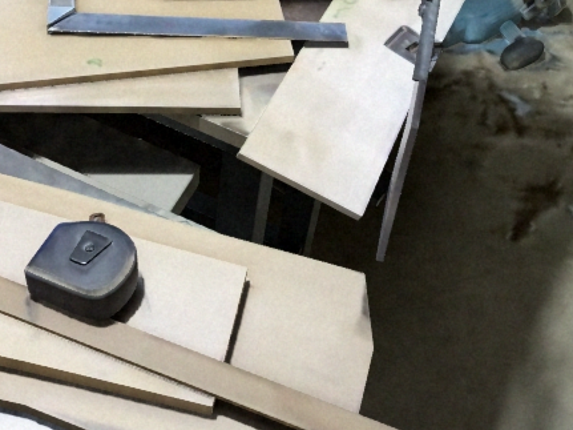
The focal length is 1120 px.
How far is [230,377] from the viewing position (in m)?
0.969

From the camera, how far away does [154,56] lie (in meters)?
1.179

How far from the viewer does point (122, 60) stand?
1171mm

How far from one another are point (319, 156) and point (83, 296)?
31.0 centimetres

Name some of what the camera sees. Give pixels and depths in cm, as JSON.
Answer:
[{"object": "dark tape measure", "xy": [76, 268], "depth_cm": 96.7}, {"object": "steel square", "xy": [88, 23], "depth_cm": 118.4}]

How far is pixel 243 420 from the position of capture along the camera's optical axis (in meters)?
0.976

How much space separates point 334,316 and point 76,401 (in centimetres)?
24.5

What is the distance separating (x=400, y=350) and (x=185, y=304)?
3.583 feet

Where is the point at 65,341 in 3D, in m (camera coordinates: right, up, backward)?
(-0.191, -0.109, -0.979)

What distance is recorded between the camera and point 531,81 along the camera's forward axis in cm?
247.0

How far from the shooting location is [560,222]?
7.422ft

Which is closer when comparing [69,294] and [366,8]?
[69,294]

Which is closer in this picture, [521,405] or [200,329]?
[200,329]

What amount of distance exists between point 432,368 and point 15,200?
113.1cm

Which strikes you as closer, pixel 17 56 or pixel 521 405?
pixel 17 56

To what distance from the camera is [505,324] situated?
2.106 metres

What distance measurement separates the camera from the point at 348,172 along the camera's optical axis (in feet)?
3.750

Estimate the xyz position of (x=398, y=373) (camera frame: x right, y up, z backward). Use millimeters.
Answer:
(200, -283, -2022)
